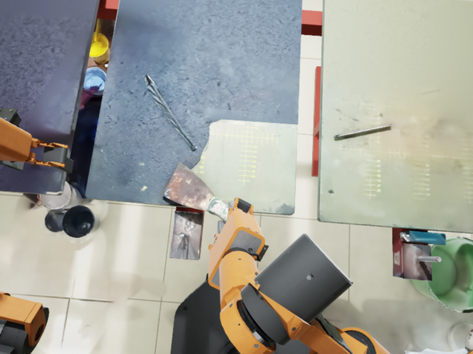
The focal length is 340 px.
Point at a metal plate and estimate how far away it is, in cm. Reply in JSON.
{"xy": [185, 224], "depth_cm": 65.3}
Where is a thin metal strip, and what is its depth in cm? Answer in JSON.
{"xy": [385, 126], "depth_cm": 67.4}
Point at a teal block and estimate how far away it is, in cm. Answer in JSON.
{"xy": [408, 235], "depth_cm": 64.9}
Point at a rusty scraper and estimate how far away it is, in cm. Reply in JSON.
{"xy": [185, 194], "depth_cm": 62.9}
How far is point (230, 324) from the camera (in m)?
0.260
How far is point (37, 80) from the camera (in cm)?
69.7
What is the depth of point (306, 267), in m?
0.249
